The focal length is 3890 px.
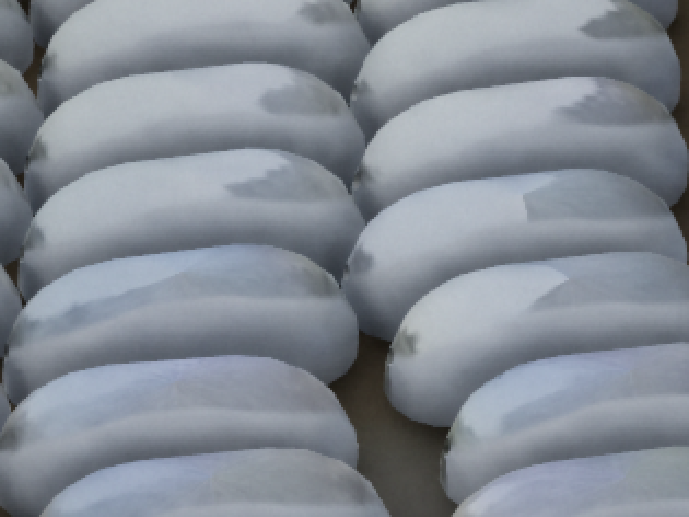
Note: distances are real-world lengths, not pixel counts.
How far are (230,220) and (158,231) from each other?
20 millimetres

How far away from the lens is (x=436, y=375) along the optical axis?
1.050 meters

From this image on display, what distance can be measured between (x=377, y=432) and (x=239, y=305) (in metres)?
0.054

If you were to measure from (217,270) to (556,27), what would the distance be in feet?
0.436

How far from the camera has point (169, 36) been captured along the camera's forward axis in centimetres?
110.9

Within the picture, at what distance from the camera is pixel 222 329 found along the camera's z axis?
3.433 feet

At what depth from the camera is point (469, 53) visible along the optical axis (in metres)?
1.107

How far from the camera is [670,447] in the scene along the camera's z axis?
1016 millimetres

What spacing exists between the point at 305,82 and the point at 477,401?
0.120m

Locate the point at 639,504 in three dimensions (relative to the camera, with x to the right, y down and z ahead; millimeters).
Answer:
(76, 63, 1001)

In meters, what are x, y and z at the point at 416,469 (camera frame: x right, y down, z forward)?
(0.020, 0.057, 1.054)

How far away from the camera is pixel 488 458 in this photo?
1.028 metres

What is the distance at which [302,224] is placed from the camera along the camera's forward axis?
3.522ft

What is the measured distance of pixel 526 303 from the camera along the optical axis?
3.424ft

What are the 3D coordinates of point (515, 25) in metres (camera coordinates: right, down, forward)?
(0.049, -0.066, 1.110)

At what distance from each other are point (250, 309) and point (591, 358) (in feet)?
0.305

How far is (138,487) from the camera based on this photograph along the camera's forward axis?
1.001m
